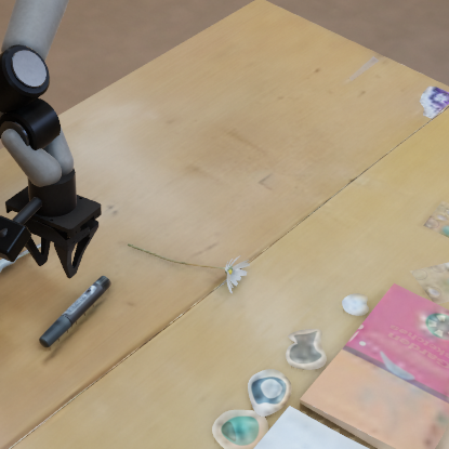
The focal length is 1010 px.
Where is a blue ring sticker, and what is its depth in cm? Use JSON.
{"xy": [278, 390], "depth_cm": 122.9}
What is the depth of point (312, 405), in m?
1.195
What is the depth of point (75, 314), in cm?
130.6
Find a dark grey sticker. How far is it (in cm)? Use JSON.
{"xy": [305, 348], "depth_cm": 127.6}
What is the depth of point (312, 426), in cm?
115.2
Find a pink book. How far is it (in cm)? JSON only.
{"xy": [432, 361], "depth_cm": 123.5}
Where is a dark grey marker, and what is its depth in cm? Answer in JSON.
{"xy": [103, 282], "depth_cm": 134.3}
